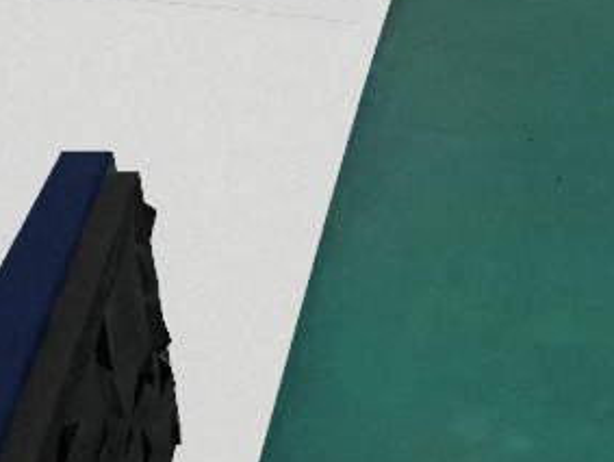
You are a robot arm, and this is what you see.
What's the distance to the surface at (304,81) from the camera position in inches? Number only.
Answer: 9.6
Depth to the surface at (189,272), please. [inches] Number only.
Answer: 8.3
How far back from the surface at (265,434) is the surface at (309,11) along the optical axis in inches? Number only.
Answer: 2.8
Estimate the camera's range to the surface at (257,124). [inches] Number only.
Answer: 9.3
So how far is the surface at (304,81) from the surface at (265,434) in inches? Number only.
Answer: 3.2
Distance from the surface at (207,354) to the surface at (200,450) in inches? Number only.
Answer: 0.7
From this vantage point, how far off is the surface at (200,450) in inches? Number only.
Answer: 7.3
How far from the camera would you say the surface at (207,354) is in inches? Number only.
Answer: 7.8
